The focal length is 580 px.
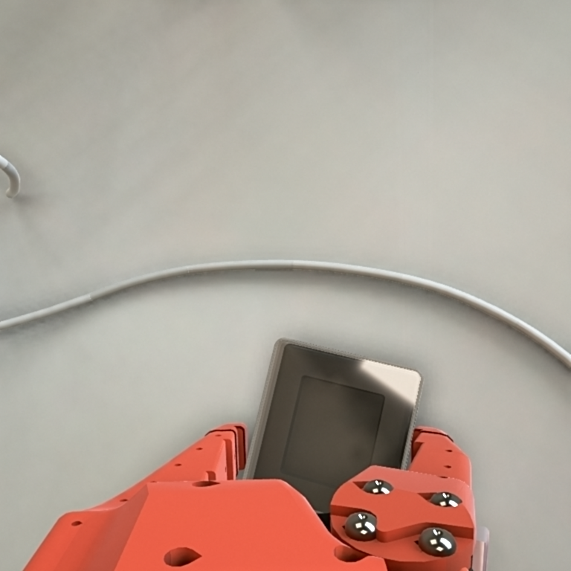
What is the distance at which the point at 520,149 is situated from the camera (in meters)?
0.19

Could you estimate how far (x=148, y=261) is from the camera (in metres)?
0.21

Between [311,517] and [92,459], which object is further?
[92,459]

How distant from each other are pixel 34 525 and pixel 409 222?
165 mm

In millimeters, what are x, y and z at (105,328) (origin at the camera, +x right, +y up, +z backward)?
(-64, -15, -208)

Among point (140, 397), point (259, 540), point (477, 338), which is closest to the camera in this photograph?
point (259, 540)

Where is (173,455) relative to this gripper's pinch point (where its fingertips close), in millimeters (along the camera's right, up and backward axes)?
(-40, -15, -29)

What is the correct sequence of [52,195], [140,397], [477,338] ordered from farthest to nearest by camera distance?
[52,195] > [140,397] > [477,338]

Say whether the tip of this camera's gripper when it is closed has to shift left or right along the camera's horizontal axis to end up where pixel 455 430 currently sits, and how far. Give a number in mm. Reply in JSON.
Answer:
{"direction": "right", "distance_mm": 50}

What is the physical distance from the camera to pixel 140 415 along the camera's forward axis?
20.0 cm

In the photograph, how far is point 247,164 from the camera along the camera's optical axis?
0.21 meters

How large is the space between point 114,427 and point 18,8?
0.17m

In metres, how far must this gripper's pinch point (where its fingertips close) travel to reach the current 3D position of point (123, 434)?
0.07

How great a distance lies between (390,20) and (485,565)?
0.17 m

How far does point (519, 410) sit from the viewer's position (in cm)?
17.5

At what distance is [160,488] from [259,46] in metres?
0.17

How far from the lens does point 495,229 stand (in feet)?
0.61

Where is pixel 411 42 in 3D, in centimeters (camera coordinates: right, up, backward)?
(4.3, 8.4, -20.1)

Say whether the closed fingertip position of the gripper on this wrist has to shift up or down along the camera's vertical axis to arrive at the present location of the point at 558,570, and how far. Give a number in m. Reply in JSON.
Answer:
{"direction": "down", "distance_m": 0.039}

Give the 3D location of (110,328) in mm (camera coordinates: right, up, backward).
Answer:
(-62, -15, -207)

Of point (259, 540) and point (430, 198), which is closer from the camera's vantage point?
point (259, 540)

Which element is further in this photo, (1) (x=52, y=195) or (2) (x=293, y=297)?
(1) (x=52, y=195)

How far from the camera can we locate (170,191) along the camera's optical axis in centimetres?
21.1

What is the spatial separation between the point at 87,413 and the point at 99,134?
0.10 m

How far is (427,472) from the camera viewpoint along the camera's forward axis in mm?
125

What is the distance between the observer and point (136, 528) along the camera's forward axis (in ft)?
0.26
